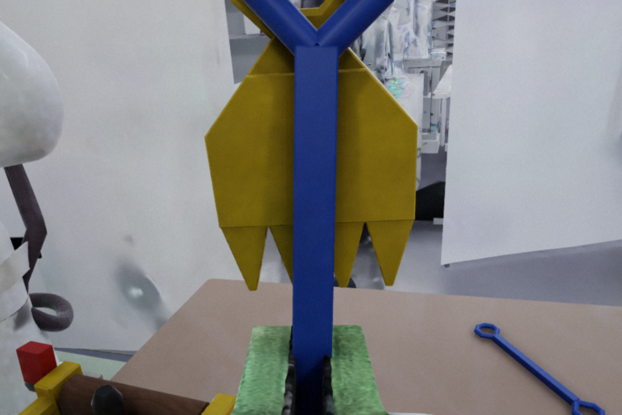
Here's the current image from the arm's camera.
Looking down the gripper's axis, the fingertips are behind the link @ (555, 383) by 306mm.
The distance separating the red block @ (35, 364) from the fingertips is 191mm.
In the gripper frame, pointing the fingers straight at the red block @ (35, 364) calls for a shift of 129mm left and 50mm down.
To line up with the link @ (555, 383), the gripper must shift right.
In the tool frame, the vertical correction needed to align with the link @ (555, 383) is 137mm down.
